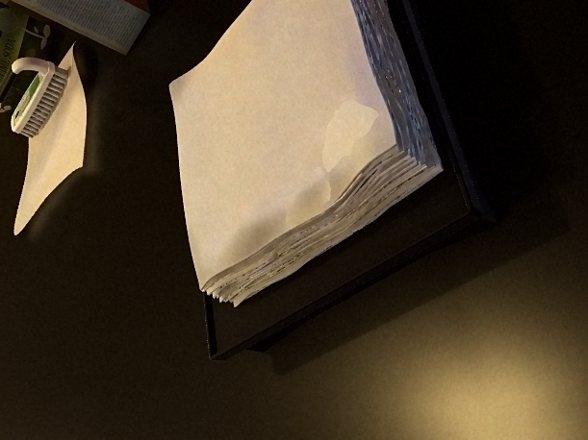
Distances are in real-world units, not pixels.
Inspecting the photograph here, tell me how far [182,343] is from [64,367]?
207mm

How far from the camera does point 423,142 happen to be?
42.7 cm

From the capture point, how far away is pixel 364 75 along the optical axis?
1.401ft

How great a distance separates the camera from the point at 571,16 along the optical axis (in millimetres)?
431

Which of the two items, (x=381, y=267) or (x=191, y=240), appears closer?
(x=381, y=267)

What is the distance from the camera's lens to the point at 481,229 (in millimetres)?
431

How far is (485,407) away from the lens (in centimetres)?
40.1

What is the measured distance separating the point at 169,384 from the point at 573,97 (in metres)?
0.37

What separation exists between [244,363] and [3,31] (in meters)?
0.70

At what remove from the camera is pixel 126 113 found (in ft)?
2.75

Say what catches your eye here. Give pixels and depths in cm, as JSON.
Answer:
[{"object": "black napkin holder", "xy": [345, 270], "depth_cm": 45.6}, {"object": "white napkin", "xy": [63, 119], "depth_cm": 96.6}]

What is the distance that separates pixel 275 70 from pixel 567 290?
8.56 inches

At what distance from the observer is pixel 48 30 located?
109.9 cm

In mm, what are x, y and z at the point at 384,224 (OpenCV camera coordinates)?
(50, 2, 442)

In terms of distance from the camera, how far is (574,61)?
422 millimetres

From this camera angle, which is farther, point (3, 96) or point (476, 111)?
point (3, 96)

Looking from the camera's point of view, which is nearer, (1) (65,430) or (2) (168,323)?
(2) (168,323)

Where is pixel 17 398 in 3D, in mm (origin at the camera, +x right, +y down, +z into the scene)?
(-294, 190, 843)
